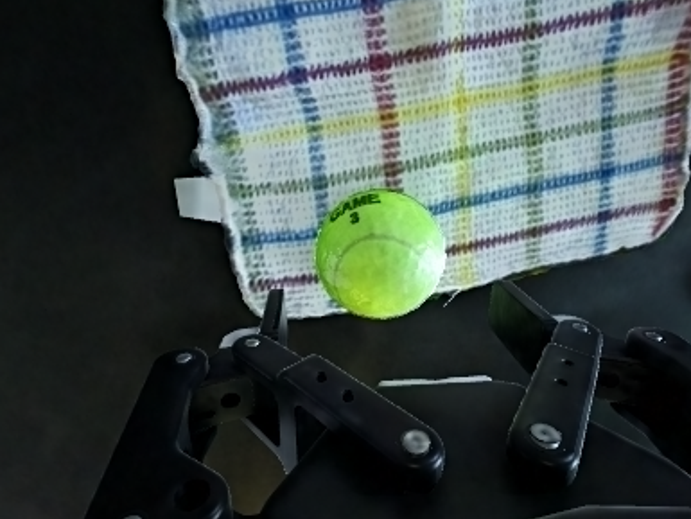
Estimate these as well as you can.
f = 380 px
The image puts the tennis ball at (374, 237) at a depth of 17 centimetres.
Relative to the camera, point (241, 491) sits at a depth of 31 centimetres.
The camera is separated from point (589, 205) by 25 centimetres.
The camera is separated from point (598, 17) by 21 centimetres.
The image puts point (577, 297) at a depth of 27 centimetres.
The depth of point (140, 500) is 6 centimetres.
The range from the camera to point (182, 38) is 19 centimetres.
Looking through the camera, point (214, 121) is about 20 centimetres away.
